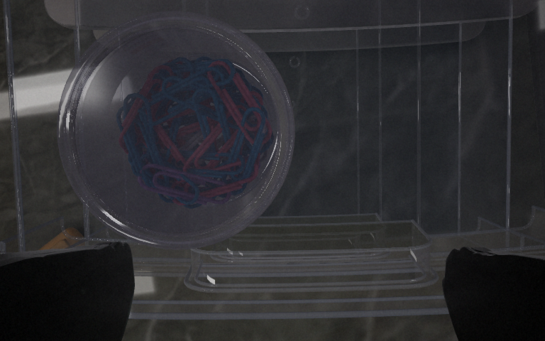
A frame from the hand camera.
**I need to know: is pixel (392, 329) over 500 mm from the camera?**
No.

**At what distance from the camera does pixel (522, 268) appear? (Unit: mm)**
80 mm.

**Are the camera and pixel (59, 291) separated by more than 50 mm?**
Yes.

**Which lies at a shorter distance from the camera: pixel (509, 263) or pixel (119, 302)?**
Pixel (509, 263).

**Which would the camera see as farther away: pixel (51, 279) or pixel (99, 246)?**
Pixel (99, 246).

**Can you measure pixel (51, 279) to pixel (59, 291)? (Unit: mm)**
5 mm.

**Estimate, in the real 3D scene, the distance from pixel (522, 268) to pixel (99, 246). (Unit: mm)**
72 mm.

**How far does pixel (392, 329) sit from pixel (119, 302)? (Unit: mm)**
264 mm.

